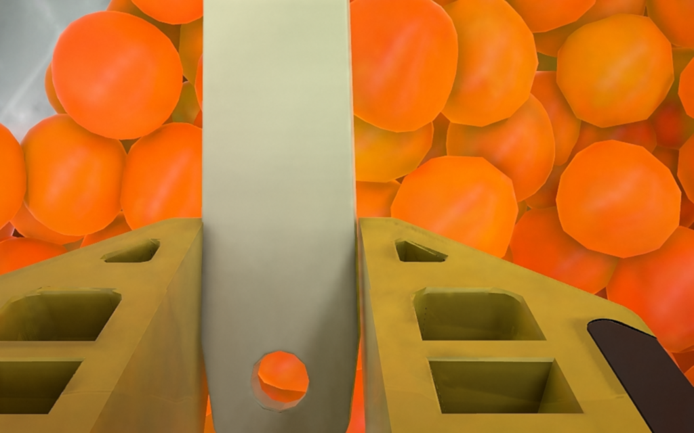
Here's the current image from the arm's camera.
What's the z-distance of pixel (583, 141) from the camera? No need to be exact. 21 centimetres
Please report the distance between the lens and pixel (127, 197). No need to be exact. 20 centimetres
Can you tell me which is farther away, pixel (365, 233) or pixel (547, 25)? pixel (547, 25)
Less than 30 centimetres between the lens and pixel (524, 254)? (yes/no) yes
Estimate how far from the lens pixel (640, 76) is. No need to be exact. 19 centimetres
